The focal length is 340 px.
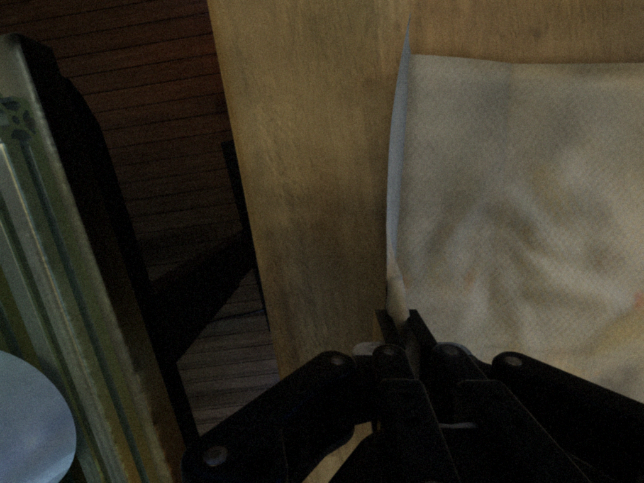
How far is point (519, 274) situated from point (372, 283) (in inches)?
4.22

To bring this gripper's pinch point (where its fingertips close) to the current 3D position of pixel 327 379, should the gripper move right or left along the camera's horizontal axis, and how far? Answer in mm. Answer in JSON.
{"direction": "left", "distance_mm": 32}

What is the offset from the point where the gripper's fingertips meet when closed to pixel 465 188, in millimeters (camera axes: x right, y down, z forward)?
(62, -77, 66)

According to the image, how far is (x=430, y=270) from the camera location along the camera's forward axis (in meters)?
0.241

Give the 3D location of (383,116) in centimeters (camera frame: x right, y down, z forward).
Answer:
(4.2, -8.6, 23.6)

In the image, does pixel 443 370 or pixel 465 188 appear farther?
pixel 465 188

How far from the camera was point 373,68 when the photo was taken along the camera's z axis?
231 millimetres

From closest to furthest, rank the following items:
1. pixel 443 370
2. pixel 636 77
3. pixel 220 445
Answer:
pixel 220 445
pixel 443 370
pixel 636 77

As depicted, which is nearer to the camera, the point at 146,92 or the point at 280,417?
the point at 280,417

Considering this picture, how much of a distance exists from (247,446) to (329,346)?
0.195 metres

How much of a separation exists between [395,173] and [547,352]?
0.197m

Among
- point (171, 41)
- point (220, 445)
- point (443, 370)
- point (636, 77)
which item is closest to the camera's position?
point (220, 445)

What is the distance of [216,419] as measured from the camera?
1.303m

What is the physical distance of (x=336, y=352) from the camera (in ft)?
0.387

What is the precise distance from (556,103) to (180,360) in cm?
134.0

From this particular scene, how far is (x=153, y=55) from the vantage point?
1.067 metres

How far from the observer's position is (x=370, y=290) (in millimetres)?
260

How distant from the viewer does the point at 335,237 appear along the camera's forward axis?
253 mm

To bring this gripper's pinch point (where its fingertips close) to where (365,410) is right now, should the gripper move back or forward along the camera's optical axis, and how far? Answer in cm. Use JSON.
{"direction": "back", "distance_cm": 5.2}

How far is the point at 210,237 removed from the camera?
1.171 meters

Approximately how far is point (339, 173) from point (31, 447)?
0.298 metres

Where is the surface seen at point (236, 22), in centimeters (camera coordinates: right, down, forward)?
(-5.6, -14.4, 22.7)

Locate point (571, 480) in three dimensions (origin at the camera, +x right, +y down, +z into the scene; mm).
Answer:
(47, 45, 65)

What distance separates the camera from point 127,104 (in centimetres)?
109.6

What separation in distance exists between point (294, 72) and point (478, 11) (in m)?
0.125

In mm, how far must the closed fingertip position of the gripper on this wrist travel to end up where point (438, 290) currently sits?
93

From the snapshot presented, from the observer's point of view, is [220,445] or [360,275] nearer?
[220,445]
